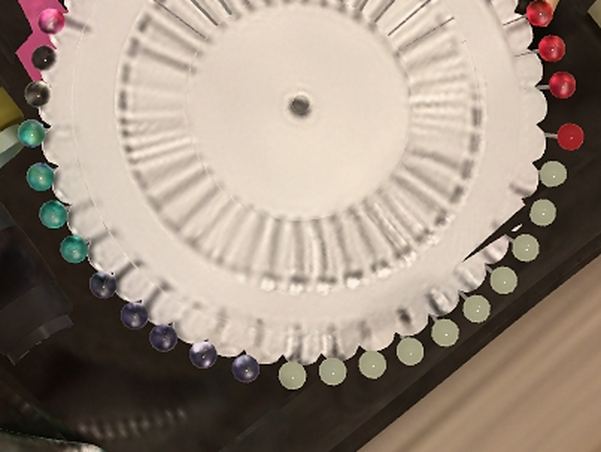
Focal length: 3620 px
The real-world distance between the white pin wheel at <219, 91> and the spot at pixel <23, 79> is approximately 1.5 inches.
Along the camera's viewing axis, the white pin wheel at <219, 91> is 21.6 inches out.
From where the picture was taken, the spot at pixel <64, 343> is about 22.1 inches away.
The spot at pixel <23, 79> sits 22.4 inches from the camera.
The distance from the camera to the spot at pixel <330, 2> is 21.9 inches.
